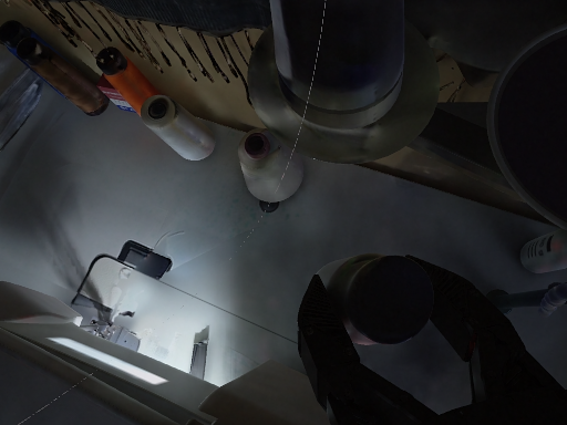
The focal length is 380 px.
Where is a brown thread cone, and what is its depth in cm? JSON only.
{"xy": [69, 75], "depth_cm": 51.3}
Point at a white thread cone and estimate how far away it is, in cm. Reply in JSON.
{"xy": [188, 133], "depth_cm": 46.8}
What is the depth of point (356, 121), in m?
0.186
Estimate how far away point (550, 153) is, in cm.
17.1
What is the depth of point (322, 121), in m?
0.191
